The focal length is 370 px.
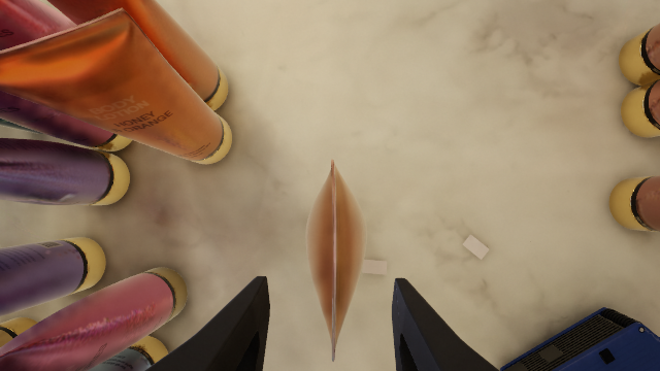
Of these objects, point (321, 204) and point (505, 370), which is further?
point (505, 370)

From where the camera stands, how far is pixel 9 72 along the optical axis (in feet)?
0.50

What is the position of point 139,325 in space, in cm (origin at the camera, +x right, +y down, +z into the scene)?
(-12.7, 9.4, 24.7)

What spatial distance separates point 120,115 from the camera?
19.8 cm

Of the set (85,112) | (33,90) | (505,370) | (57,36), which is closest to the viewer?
(57,36)

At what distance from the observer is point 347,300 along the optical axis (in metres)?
0.15

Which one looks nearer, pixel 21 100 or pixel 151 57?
pixel 151 57

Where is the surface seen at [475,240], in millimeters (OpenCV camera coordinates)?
(130, 49, 329)

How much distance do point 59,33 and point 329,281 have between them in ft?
0.47

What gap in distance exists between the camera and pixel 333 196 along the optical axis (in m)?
0.14

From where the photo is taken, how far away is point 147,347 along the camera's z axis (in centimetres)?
31.0

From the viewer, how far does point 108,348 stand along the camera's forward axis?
218 millimetres

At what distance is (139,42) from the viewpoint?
0.16 meters

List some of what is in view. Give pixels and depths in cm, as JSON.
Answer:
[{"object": "white price label", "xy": [377, 269], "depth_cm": 32.9}, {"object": "orange lotion tube", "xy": [337, 241], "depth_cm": 14.4}, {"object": "purple lotion tube", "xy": [51, 262], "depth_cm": 27.1}, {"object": "pink lotion tube", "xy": [106, 317], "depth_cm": 20.9}]

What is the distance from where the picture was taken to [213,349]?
0.07m

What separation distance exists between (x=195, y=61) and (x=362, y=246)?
175 mm

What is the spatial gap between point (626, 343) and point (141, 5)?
387 millimetres

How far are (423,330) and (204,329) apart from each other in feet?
0.15
